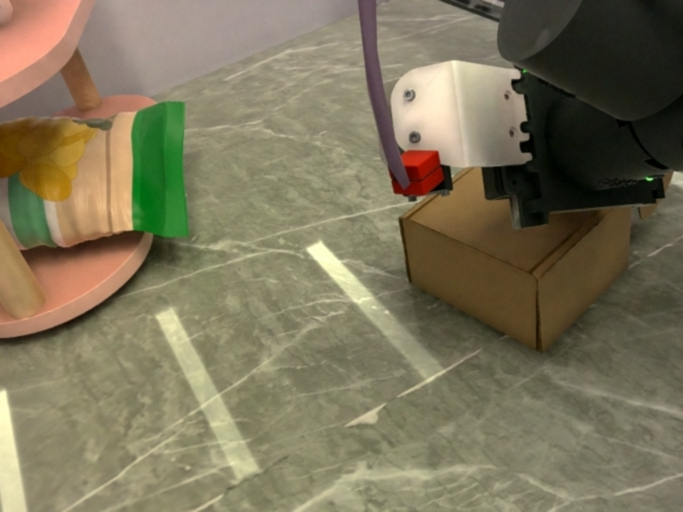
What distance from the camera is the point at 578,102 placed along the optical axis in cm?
33.0

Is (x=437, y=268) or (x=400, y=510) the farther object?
(x=437, y=268)

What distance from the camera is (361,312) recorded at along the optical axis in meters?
0.49

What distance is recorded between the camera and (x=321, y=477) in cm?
39.5

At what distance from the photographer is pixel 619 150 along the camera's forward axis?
1.023 ft

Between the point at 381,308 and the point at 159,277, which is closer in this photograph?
the point at 381,308

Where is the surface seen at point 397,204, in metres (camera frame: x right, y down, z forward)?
(0.048, -0.043, 0.587)

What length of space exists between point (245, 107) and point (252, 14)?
0.24 metres

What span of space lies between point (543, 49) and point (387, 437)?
24.5 cm

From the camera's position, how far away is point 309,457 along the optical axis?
1.336 feet

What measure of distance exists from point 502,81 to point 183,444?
0.936ft

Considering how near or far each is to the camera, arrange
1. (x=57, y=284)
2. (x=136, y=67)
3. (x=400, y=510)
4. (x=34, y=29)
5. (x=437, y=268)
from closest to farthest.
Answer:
(x=400, y=510)
(x=437, y=268)
(x=34, y=29)
(x=57, y=284)
(x=136, y=67)

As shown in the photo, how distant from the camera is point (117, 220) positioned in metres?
0.55

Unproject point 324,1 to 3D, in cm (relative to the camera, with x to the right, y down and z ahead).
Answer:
(-2.5, -36.8, 100.5)

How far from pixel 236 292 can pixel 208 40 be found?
53.7cm

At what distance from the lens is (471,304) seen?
460 mm

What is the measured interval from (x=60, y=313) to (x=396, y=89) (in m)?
0.33

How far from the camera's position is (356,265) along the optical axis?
536mm

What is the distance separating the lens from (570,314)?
1.440 feet

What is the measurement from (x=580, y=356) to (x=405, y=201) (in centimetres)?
21.6

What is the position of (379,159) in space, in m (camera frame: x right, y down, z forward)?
(0.035, -0.090, 0.649)

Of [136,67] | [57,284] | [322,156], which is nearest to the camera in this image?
[57,284]

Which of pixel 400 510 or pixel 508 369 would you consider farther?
pixel 508 369
